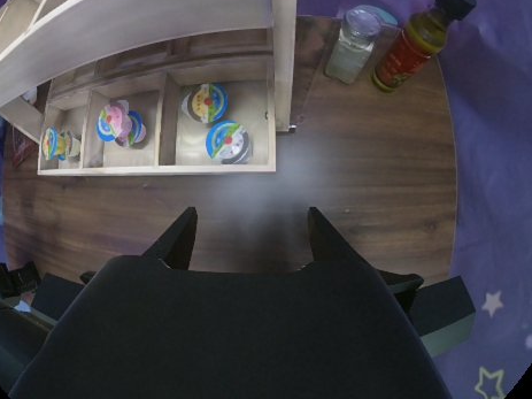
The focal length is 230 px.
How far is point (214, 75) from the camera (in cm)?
26.6
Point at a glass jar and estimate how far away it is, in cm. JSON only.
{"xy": [340, 60], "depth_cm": 22.9}
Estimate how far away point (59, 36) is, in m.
0.07
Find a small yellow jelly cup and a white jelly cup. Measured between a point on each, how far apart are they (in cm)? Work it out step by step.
Small yellow jelly cup: at (202, 102), depth ≈ 25.2 cm
White jelly cup: at (234, 150), depth ≈ 24.7 cm
Offset across the image ≈ 7.0 cm
Depth offset = 25.2 − 24.7 = 0.5 cm
Straight-line distance = √(offset across the image² + depth offset²) = √(7.0² + 0.5²) = 7.0 cm
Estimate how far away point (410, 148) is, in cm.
26.4
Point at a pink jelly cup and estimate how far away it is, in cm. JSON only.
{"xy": [137, 128], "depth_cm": 26.0}
